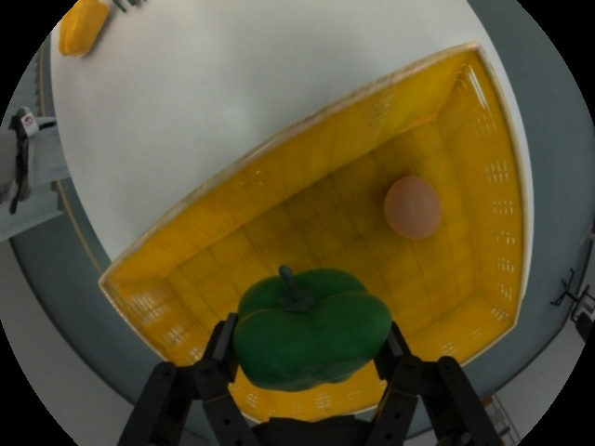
> Please report the distance between the lens and the light brown egg seen at x=407, y=205. Round it. Say it as you would aloud.
Fourteen centimetres
> Tell me the distance from the viewpoint to the green bell pepper seen at x=274, y=344. Round it. Say it as you would aloud.
Eight centimetres
> Camera-to-spot at pixel x=301, y=263 range? Round it. Say it as you would aloud.
Twenty centimetres
> For this image, determine the depth of the spot at pixel x=502, y=164. Round it. Say it as you would aloud.
Twelve centimetres
> How far away does the spot at pixel x=227, y=118 sit from the point where this was shot? Round it. Say it as you would aloud.
Seventeen centimetres
> Now determine: the spot at pixel x=331, y=61 or the spot at pixel x=362, y=322, which is farther from the camera?
The spot at pixel x=331, y=61
> Say which is nearer to the lens: the spot at pixel x=165, y=144 or the spot at pixel x=196, y=208.
The spot at pixel x=196, y=208
